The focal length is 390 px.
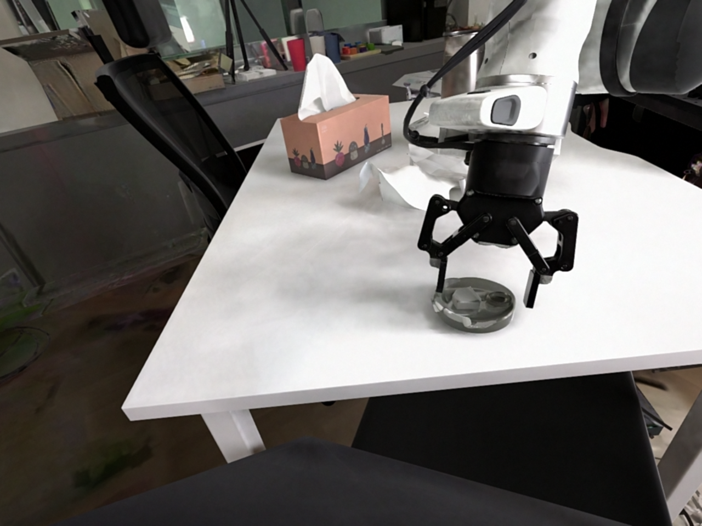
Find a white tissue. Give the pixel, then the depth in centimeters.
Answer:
(328, 80), 83.5 centimeters

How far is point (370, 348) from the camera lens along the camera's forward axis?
0.414 metres

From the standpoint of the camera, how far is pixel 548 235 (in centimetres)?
55.2

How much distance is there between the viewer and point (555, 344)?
388 mm

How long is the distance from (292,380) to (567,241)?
0.302m

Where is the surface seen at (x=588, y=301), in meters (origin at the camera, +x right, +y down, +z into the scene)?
(0.266, 0.043, 0.434)

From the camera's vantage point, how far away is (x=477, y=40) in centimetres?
30.9

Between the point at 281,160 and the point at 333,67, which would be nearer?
the point at 333,67

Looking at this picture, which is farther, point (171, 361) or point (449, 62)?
point (171, 361)

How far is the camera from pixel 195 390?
1.301 ft

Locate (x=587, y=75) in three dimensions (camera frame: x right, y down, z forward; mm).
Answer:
(227, -180, 372)

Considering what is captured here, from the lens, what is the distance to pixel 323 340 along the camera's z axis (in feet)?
1.422

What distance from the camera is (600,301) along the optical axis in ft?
1.413

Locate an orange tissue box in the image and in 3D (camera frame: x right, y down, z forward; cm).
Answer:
(316, 152), at (-7.2, -23.1, 80.6)

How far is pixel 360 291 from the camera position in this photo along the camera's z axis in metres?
0.499

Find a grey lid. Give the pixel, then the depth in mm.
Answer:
[491,305], 429 mm

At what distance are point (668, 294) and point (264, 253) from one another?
52.2cm

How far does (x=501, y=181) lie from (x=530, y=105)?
6.6 centimetres

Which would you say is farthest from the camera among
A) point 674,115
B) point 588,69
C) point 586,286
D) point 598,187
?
point 674,115

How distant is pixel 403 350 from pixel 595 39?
342mm
